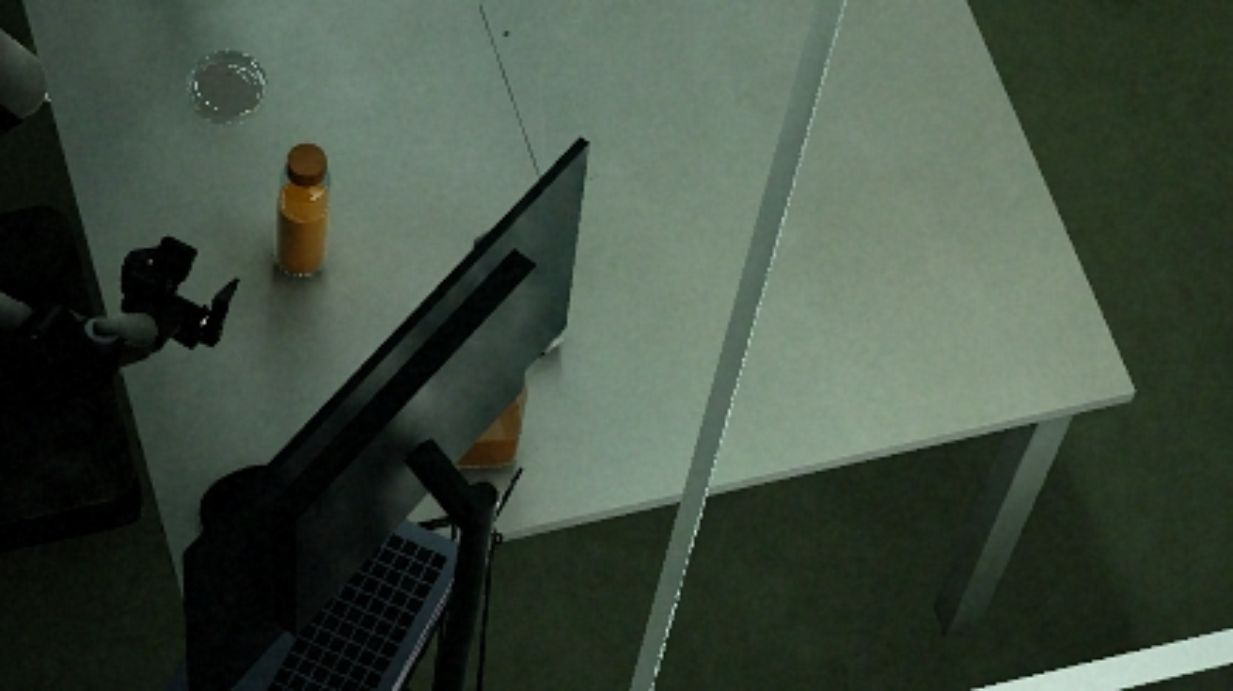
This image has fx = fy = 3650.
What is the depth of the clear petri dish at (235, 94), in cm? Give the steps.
Physical span ≈ 10.3 cm
Opposite edges: (186, 88), (267, 88)
Span in the image = 267 - 186 = 81 px
Depth = focal length · physical span / span in the image = 3650 · 10.3 / 81 = 464.1 cm
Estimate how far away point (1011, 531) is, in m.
4.903
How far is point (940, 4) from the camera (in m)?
4.831
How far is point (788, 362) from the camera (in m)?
4.527
